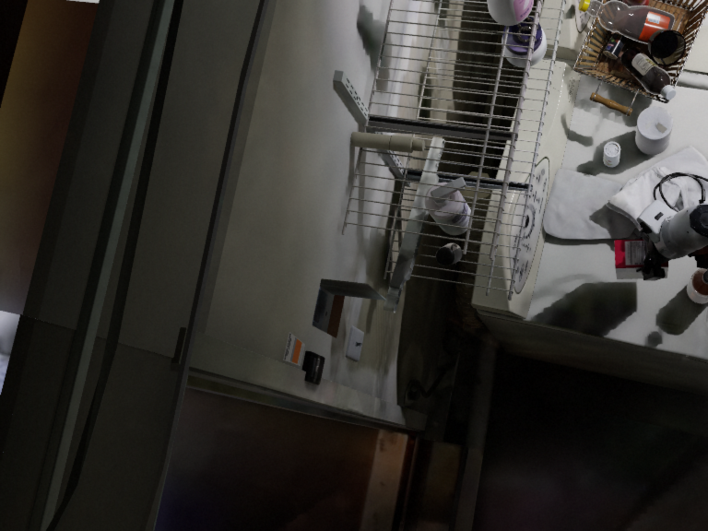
Prompt: Say the depth of the beige cylinder located at (x=381, y=143). Give it in feet. Reply in plain English.
Response: Its depth is about 6.8ft.

Prompt: Which is the far one, the point at (x=538, y=242) or the point at (x=443, y=274)? Reply in plain English.
Response: The point at (x=443, y=274), by depth.

Prompt: Give the depth of the dark bottle located at (x=636, y=63) relative to the camera. Give it in feet. Reply in plain English.
Response: Looks like 8.7ft.

